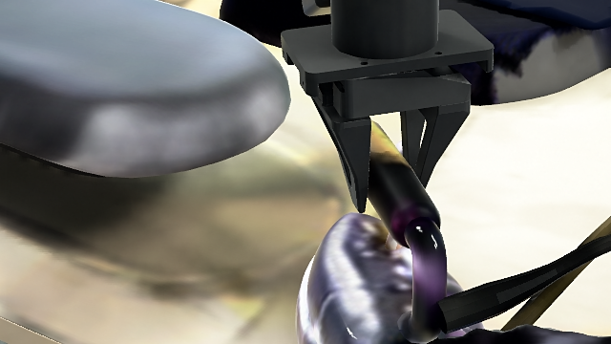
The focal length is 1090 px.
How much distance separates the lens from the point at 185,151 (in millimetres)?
739

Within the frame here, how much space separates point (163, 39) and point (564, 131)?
13.89 inches

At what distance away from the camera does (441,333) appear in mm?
599

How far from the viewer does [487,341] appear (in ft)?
1.836

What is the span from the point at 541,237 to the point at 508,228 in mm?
26

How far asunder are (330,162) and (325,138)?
4.7 cm

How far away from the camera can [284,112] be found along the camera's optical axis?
2.589 feet

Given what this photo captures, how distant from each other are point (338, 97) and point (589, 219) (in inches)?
12.61

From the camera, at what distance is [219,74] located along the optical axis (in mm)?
779

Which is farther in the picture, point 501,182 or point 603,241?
point 501,182

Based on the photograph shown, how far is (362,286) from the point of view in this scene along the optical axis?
2.114 feet

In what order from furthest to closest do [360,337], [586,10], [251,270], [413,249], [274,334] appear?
[586,10] → [251,270] → [274,334] → [360,337] → [413,249]

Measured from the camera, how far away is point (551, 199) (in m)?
0.835

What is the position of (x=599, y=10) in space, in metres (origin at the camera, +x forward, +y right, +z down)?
(1.000, 0.270, -0.149)

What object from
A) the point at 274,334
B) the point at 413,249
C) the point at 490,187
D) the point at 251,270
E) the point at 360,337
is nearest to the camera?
the point at 413,249

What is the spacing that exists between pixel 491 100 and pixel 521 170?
0.418ft

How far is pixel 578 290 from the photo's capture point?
2.382 ft

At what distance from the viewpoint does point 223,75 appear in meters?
0.777

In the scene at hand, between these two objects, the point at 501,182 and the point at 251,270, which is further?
the point at 501,182

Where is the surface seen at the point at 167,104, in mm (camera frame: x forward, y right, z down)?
(746, -95, -46)

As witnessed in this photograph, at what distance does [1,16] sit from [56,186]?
158 mm

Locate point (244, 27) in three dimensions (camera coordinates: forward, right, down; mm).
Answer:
(1156, -64, -154)

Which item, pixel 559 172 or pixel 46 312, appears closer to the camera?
pixel 46 312
